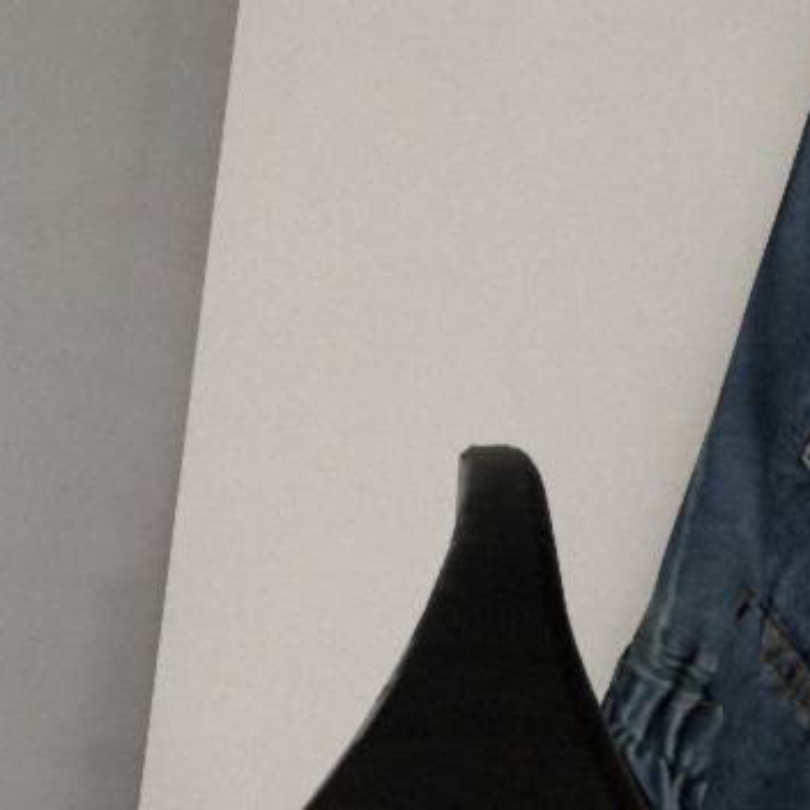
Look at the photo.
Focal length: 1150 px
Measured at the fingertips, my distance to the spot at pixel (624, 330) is 226 millimeters.
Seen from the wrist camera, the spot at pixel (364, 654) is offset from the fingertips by 32 millimeters left.
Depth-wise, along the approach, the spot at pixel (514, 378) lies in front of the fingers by 233 millimeters.
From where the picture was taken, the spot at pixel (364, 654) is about 438 millimeters away.
